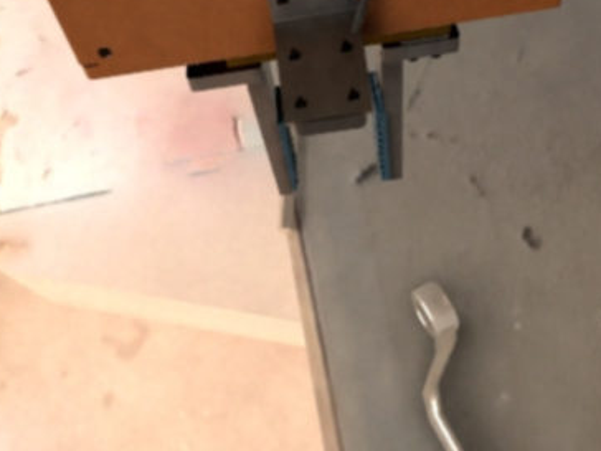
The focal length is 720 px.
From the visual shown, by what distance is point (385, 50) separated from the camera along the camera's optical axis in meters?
0.245

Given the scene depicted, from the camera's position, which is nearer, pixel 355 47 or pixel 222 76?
pixel 355 47

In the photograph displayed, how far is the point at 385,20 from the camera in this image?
231 millimetres

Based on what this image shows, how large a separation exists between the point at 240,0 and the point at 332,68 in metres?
0.035

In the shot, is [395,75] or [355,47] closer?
[355,47]

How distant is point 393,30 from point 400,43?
11 millimetres

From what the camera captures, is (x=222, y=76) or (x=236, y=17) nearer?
(x=236, y=17)

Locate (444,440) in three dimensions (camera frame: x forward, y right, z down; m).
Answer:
(0.312, 0.062, 0.093)

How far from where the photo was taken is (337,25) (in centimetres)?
22.4

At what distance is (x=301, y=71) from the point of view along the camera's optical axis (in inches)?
8.71

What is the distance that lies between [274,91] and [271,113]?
0.061 ft

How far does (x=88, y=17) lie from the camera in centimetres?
22.3

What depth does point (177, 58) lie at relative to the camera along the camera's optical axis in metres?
0.238

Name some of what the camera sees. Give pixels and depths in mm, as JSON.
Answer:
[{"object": "silver offset ring spanner", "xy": [430, 299], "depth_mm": 327}]

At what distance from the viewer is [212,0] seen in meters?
0.221

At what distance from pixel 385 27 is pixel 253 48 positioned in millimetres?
43

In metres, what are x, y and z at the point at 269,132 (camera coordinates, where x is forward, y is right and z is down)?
(0.282, -0.012, -0.036)

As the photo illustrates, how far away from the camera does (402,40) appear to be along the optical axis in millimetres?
244
